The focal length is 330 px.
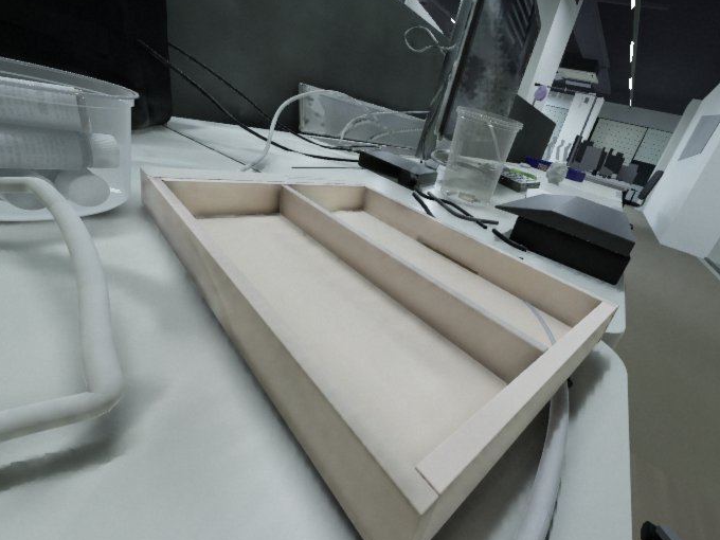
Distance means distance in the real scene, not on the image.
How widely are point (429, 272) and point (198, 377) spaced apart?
6.09 inches

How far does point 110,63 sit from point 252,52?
0.36 metres

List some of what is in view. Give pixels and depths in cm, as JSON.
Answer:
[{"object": "black power adapter", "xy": [391, 163], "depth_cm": 54.9}, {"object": "black box", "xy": [606, 268], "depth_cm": 30.3}, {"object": "dark grey slab", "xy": [567, 217], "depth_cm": 31.1}, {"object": "light grey cable", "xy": [540, 495], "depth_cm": 9.8}, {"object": "wooden tray", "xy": [377, 402], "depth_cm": 12.6}]

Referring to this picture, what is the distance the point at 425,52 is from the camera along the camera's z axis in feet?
3.48

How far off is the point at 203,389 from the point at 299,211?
0.541 feet

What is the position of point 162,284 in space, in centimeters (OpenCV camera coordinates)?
(-9.4, 0.6, 18.4)

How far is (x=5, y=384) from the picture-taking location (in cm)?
12.5

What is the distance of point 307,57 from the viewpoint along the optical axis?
789 millimetres

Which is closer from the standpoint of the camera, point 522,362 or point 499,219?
point 522,362

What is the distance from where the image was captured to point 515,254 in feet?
1.09

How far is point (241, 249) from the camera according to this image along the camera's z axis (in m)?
0.23

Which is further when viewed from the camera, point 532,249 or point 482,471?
point 532,249

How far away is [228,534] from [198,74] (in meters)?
0.76

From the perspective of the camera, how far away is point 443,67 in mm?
851

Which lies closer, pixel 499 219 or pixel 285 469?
pixel 285 469

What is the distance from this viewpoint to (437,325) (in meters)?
0.17

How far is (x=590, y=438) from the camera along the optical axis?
12.9 cm

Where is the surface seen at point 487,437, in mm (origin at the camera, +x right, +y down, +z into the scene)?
(36, 46, 86)
